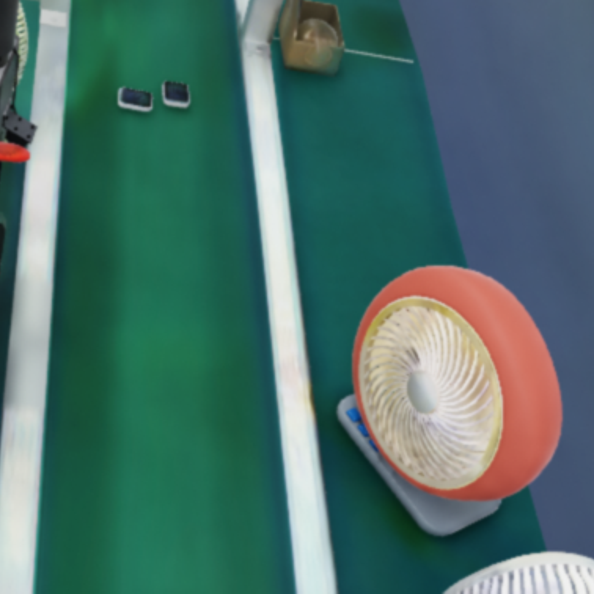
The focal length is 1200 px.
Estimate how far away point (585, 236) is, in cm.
292.6
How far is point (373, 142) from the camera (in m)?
1.74
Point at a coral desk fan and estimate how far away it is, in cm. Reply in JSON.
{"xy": [494, 392], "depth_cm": 115.6}
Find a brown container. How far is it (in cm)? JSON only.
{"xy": [319, 24], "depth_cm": 180.3}
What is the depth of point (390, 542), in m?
1.27
